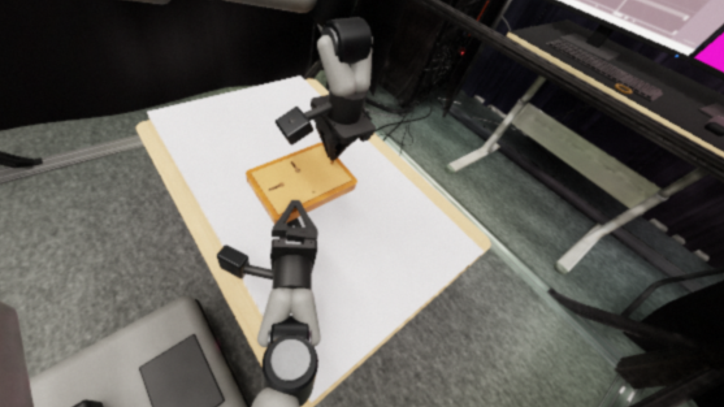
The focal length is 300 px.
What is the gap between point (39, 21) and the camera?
1.024m

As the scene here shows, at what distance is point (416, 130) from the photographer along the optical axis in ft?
6.687

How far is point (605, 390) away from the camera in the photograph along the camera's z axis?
4.266 feet

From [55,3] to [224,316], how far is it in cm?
142.6

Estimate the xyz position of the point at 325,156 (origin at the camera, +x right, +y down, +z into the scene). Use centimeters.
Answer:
(-7.8, -9.3, 56.4)

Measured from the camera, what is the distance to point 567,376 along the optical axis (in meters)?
1.291

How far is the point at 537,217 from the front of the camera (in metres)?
1.811

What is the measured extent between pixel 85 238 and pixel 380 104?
70.34 inches

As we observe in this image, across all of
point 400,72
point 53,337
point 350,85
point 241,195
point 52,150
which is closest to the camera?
point 350,85

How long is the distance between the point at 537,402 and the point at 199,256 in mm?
1386

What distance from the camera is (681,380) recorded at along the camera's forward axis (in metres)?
1.142

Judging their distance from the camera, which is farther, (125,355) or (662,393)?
(662,393)

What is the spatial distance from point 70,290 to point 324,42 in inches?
49.45

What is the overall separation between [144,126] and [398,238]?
72.8 centimetres

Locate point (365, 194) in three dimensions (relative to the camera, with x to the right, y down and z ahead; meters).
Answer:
(-0.002, -0.026, 0.756)

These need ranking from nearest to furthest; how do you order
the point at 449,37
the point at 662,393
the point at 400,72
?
the point at 662,393, the point at 449,37, the point at 400,72

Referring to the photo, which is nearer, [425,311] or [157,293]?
[157,293]

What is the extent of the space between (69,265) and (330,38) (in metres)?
1.297

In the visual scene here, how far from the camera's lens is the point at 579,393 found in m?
1.263

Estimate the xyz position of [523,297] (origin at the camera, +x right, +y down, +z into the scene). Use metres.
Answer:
(0.698, 0.414, 1.459)

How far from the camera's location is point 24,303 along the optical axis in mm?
875

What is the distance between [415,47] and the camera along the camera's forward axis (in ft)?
6.219

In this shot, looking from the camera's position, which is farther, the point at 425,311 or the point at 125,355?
the point at 425,311
